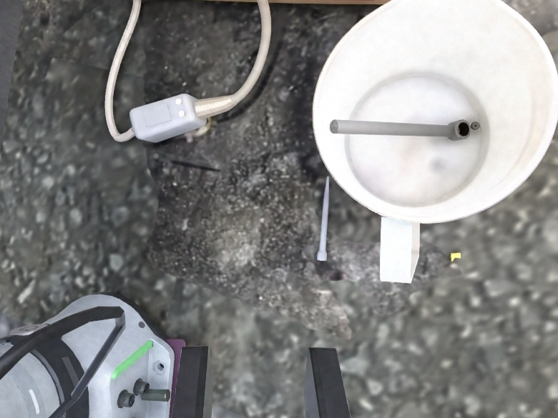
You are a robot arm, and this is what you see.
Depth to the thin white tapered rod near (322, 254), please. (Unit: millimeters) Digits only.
483

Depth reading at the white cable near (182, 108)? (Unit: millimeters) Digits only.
477

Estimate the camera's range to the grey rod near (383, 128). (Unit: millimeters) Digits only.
347

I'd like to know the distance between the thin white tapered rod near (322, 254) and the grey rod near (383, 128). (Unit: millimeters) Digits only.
177

